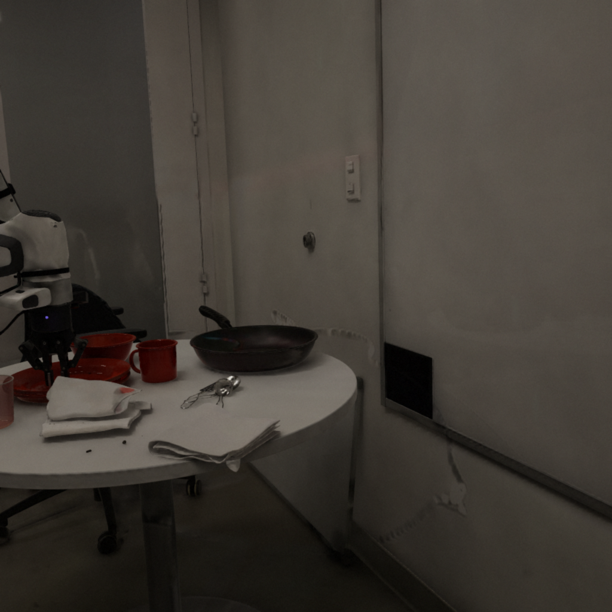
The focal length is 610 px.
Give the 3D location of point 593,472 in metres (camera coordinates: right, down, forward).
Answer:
(0.515, 0.298, 1.100)

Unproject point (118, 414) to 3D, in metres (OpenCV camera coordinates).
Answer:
(-0.339, 0.196, 1.108)

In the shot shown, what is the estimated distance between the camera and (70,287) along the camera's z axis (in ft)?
3.988

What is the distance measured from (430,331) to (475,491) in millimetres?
385

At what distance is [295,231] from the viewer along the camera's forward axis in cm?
217.6

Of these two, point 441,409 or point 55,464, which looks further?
point 441,409

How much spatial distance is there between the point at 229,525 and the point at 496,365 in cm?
129.0

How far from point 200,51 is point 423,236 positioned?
1.661 m

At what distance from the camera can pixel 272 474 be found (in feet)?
8.017

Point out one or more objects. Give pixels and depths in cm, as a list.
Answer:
- red mug [158,363]: 134.0 cm
- black frying pan [212,351]: 138.4 cm
- office chair [103,545]: 201.7 cm
- white cloth [100,414]: 106.9 cm

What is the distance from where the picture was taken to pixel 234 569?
1.911 meters

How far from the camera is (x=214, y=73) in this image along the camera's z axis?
269.8cm

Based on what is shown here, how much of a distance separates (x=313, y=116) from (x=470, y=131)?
77.6 centimetres

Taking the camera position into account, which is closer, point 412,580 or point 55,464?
point 55,464

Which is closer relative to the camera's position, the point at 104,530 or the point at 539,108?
the point at 539,108

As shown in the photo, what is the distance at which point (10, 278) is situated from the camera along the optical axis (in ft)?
8.016

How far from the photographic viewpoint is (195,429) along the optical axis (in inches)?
38.64

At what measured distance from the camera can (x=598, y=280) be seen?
1.050 metres
